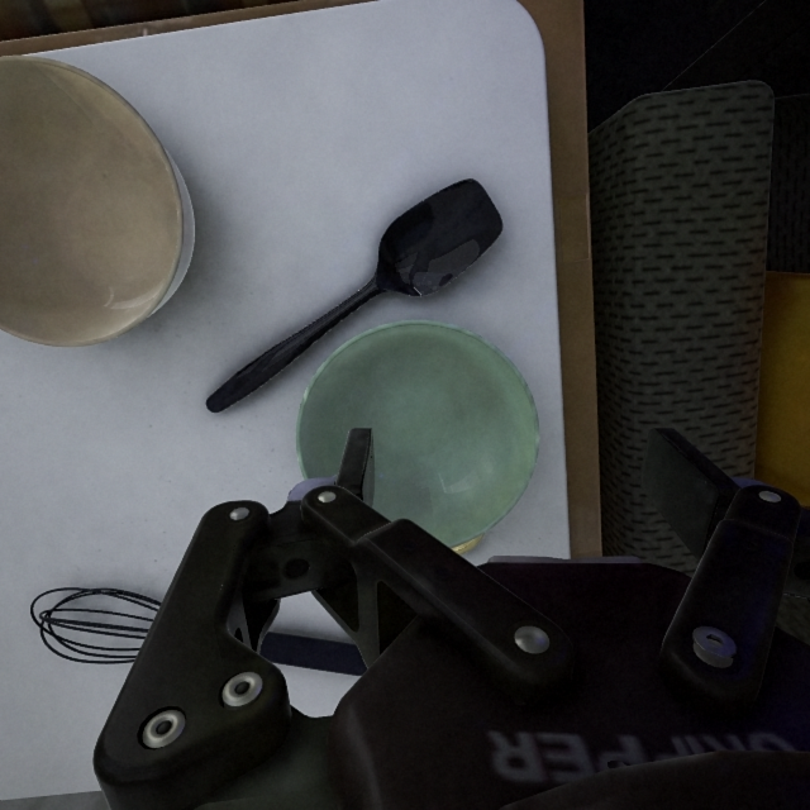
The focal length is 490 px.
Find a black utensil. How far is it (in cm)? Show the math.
Position in the image: (437, 230)
Edge pixels: (210, 410), (491, 199)
Size in pixels = √((491 − 210)² + (410 − 199)²) = 351 px
Actual size ≈ 24.6 cm
Distance from the camera = focal length × actual size ÷ size in pixels = 490 × 24.6 ÷ 351 = 34.3 cm
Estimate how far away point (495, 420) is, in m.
0.352
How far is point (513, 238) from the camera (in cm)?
34.5
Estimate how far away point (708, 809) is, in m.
0.034
